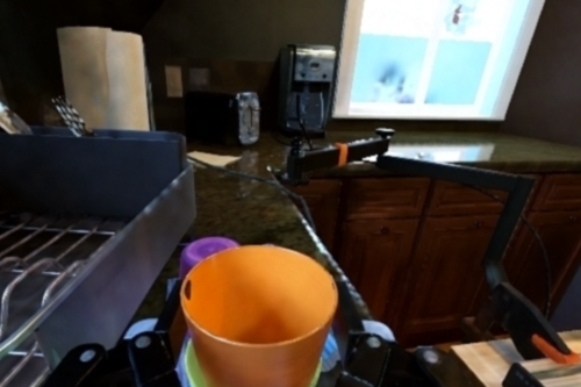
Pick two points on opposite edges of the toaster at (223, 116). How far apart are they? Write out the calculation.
Actual span ≈ 17.8 cm
Edges: (223, 90), (223, 145)
Apparent span = 145 - 90 = 55 px
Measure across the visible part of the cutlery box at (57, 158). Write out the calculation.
Actual span ≈ 11.6 cm
Edges: (55, 213), (59, 126)
Apparent span = √((59 - 55)² + (213 - 126)²) = 87 px
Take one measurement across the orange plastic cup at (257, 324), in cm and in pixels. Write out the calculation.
Actual span ≈ 6.1 cm
Edges: (187, 324), (330, 324)
Apparent span = 330 - 187 = 143 px
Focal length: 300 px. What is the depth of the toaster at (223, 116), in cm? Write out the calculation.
Depth = focal length · actual span / apparent span = 300 · 17.8 / 55 = 97.1 cm
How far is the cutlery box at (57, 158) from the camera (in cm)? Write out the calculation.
Depth = focal length · actual span / apparent span = 300 · 11.6 / 87 = 40.0 cm
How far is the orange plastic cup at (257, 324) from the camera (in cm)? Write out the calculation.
Depth = focal length · actual span / apparent span = 300 · 6.1 / 143 = 12.8 cm
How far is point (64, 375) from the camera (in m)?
0.101
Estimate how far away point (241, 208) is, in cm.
57.1
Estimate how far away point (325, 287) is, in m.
0.160
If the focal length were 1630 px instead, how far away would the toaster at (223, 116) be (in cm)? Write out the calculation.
Depth = focal length · actual span / apparent span = 1630 · 17.8 / 55 = 527.5 cm
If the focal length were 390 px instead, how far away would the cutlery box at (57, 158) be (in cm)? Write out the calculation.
Depth = focal length · actual span / apparent span = 390 · 11.6 / 87 = 52.0 cm
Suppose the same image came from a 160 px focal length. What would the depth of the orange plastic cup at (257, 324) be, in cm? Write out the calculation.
Depth = focal length · actual span / apparent span = 160 · 6.1 / 143 = 6.8 cm
